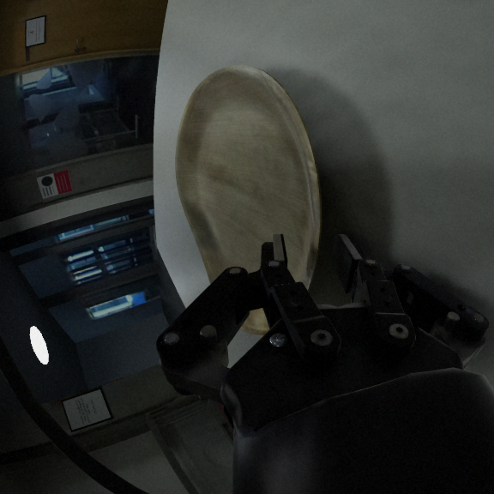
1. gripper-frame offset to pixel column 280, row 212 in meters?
left by 0.016 metres, up by 0.008 metres and forward by 0.046 metres
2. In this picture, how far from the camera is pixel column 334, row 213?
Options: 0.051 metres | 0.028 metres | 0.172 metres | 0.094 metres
0.172 metres
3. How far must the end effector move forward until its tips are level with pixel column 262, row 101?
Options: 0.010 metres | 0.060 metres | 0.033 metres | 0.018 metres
0.060 metres
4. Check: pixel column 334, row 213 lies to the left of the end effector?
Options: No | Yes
No
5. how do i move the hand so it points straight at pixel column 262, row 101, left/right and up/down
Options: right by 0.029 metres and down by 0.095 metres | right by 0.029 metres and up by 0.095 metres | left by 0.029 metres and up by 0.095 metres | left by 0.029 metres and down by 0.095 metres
left by 0.029 metres and up by 0.095 metres
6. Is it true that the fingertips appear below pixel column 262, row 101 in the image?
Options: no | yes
yes
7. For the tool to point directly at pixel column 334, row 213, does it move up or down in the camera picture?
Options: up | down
up
